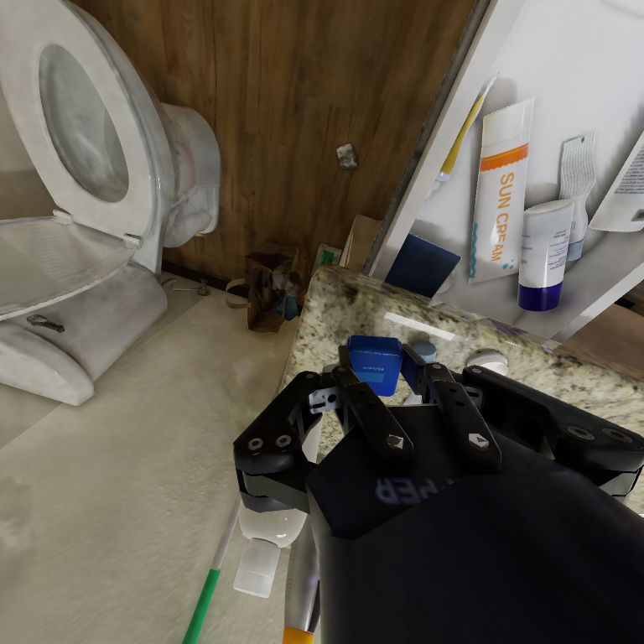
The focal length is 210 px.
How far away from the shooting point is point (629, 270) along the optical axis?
0.681 feet

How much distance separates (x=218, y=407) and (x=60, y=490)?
0.310 m

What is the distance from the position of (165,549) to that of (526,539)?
0.637 metres

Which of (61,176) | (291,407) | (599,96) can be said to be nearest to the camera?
(291,407)

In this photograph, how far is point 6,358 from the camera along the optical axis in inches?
16.71

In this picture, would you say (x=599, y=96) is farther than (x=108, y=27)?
No

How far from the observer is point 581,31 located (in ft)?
0.551

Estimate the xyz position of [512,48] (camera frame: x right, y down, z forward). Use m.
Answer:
(0.160, -0.229, 0.177)

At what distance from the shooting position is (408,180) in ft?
0.702

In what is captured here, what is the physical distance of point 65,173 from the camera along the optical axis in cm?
58.7

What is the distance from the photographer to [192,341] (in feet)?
2.610

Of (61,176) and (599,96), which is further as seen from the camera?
(61,176)

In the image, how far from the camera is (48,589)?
33.9 centimetres

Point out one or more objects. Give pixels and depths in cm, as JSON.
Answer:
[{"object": "stick", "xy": [199, 616], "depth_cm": 32.4}, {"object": "sun cream container", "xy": [507, 217], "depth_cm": 21.8}, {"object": "toilet tank lid", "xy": [63, 384], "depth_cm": 45.6}]

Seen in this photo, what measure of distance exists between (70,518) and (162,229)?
70.3 cm

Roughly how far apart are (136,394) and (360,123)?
1118 millimetres

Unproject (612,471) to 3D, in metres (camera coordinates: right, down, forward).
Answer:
(0.092, 0.048, 0.067)

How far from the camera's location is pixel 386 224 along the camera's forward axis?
0.238m
